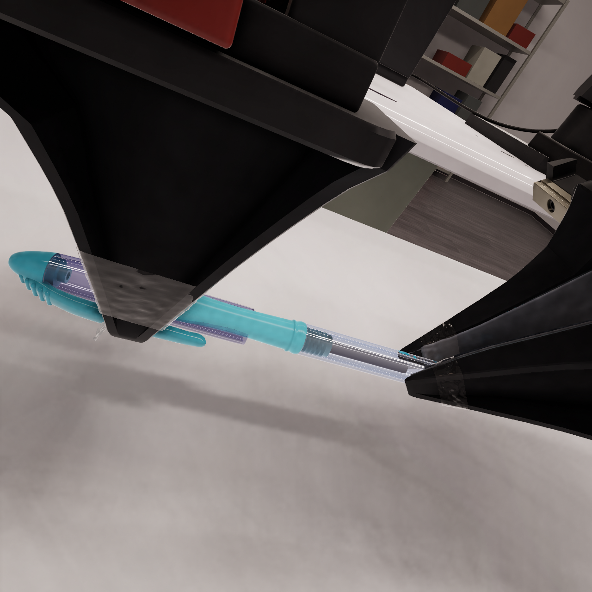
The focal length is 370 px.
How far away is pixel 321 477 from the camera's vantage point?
0.429ft

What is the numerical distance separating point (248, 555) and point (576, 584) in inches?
5.04

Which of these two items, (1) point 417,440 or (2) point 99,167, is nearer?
(2) point 99,167

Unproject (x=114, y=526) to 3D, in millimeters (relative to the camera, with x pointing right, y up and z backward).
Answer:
(-47, -60, -97)

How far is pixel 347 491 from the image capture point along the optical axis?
13.1cm

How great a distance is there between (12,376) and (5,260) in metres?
0.058

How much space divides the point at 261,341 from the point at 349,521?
6.7cm

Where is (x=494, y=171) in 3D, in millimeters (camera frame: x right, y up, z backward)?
(194, 122, -365)

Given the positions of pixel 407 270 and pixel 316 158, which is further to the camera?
pixel 407 270

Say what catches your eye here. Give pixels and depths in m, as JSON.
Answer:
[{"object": "pen", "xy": [305, 337], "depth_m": 0.114}]

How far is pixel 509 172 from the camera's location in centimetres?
37.0

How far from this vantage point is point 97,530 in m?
0.095

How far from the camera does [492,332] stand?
4.94 inches

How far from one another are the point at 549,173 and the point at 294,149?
161 mm

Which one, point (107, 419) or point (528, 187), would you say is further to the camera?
point (528, 187)

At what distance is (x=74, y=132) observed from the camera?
62 millimetres

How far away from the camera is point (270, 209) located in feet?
0.220

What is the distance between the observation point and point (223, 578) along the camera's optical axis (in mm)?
98
